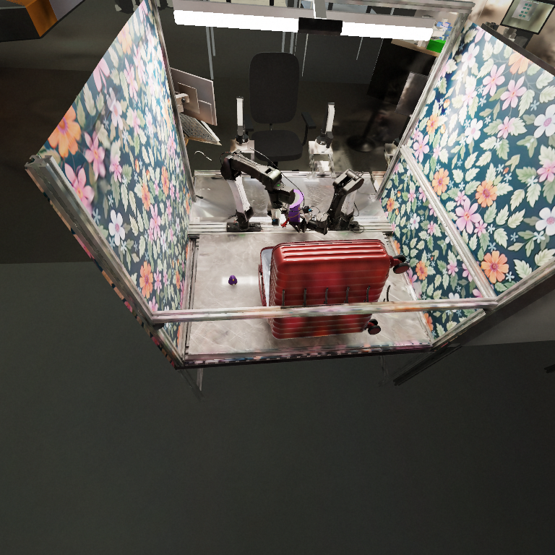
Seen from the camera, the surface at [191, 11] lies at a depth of 105.0 cm.
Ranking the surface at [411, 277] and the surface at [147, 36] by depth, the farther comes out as the surface at [411, 277].
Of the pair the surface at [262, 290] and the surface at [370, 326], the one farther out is the surface at [262, 290].
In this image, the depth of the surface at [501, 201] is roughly 102.6 cm.
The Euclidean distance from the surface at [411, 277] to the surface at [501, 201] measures 62.6 cm.
